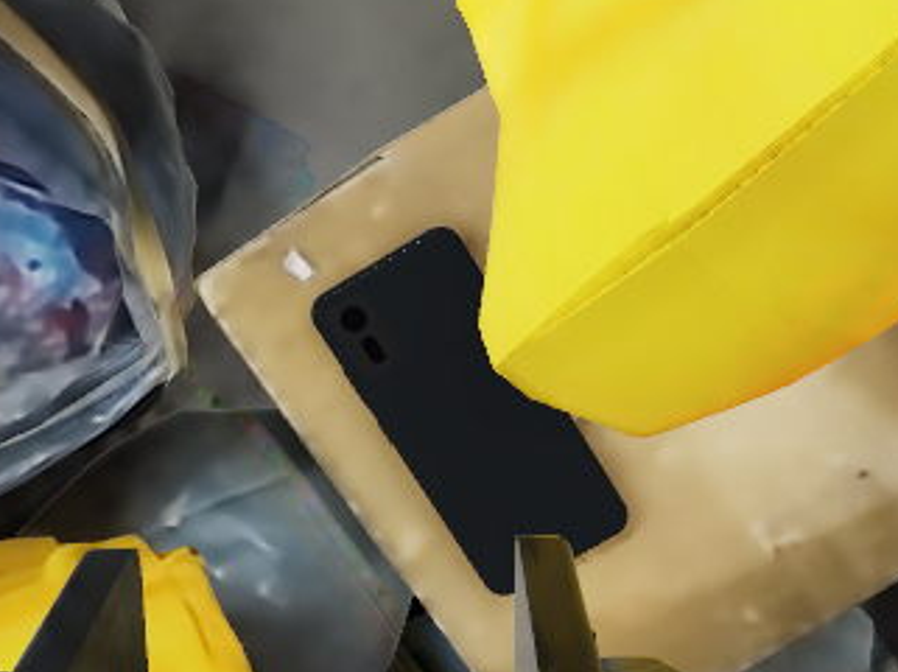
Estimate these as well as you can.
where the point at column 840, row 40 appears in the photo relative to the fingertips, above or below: above
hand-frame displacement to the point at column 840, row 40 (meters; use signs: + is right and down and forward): 0.07, -0.07, 0.02
